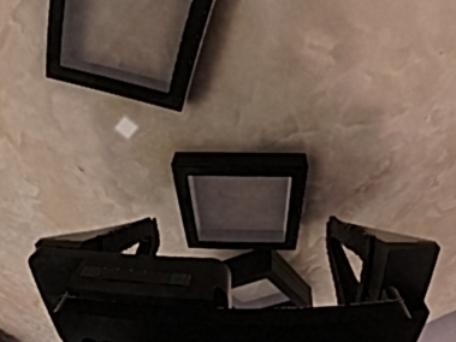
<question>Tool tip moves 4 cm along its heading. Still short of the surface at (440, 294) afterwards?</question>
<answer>Yes</answer>
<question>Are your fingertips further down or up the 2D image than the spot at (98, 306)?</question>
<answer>In the 2D image, the fingertips appear further up.</answer>
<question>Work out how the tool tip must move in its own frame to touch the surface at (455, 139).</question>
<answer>That's 12.2 cm right, 5.2 cm up and 0.6 cm forward.</answer>
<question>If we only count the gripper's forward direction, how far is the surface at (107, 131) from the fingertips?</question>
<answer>I'd say 0.8 cm.</answer>
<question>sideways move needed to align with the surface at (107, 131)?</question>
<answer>For the surface at (107, 131): 7.1 cm left.</answer>
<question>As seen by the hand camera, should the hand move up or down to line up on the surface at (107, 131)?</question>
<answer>The answer is up.</answer>
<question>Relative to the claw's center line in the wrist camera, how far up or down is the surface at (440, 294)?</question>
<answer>Should be 11.9 cm down.</answer>
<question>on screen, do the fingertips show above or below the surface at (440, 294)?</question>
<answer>The fingertips appear above the surface at (440, 294) in the image.</answer>
